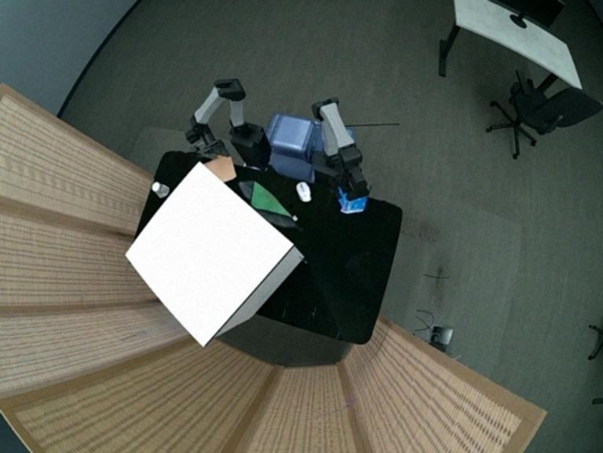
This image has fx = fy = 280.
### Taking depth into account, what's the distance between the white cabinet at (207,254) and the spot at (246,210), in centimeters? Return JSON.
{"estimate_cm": 17.0}

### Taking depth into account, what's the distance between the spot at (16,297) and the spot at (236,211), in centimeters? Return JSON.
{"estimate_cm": 110.8}

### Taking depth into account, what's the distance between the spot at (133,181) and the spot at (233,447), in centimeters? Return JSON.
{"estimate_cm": 178.0}

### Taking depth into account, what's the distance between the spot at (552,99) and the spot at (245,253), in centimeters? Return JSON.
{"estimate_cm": 217.1}

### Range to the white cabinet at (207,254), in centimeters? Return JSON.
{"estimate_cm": 76.0}

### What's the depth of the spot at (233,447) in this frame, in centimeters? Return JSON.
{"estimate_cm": 79.4}

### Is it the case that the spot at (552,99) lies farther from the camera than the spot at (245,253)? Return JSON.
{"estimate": true}

